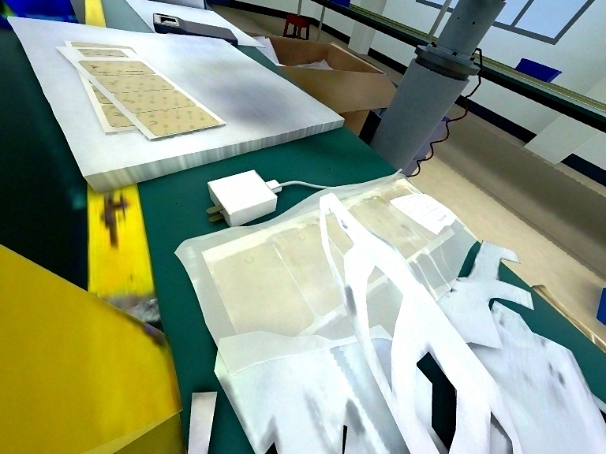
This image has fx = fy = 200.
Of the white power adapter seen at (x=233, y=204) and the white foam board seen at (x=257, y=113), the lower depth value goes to the white power adapter.
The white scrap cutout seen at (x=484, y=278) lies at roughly 0.204 metres from the camera.
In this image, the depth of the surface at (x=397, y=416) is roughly 0.094 metres.
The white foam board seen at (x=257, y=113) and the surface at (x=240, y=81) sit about 0.123 metres from each other.
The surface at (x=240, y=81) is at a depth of 0.374 metres.
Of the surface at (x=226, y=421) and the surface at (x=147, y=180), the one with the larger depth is the surface at (x=147, y=180).
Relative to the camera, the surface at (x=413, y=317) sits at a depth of 0.133 metres.
